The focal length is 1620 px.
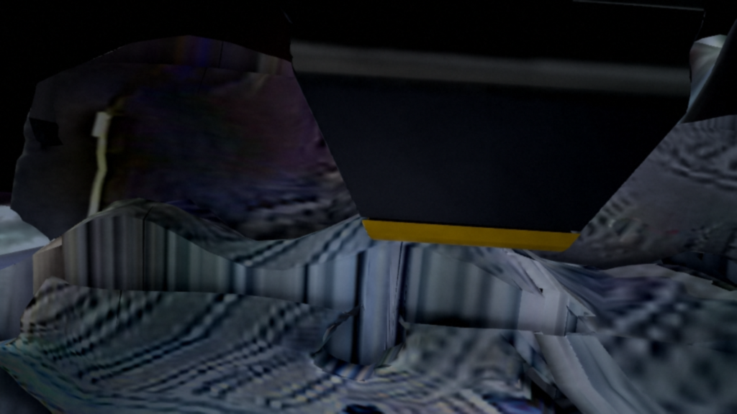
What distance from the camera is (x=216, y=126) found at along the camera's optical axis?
1.133ft

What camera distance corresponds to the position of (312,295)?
31.1cm

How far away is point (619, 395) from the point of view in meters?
0.298

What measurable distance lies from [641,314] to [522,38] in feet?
0.289

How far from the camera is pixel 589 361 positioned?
0.298 m

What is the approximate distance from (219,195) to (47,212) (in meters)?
0.047

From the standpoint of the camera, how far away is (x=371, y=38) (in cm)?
24.1

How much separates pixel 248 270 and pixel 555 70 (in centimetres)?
9.3

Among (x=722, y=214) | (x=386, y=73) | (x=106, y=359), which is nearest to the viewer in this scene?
(x=386, y=73)

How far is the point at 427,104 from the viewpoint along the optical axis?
0.242 meters

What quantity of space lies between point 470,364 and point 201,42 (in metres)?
0.111

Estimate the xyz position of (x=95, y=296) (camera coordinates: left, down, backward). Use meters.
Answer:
(0.051, 0.017, -0.303)

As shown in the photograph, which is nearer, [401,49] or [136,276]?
[401,49]

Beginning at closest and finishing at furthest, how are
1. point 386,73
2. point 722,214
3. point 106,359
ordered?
point 386,73 < point 106,359 < point 722,214

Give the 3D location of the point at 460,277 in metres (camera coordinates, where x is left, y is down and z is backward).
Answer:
(-0.017, 0.013, -0.307)

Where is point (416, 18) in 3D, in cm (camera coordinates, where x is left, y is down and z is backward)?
(-0.7, -2.8, -24.1)

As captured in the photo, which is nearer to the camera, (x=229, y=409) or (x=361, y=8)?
(x=361, y=8)

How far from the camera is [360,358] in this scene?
31.4cm

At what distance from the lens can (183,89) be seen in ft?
1.137

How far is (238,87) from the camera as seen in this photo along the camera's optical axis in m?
0.349

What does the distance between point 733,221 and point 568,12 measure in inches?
4.34

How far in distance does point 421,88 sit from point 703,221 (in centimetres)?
11.3

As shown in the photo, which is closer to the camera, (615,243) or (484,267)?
(484,267)
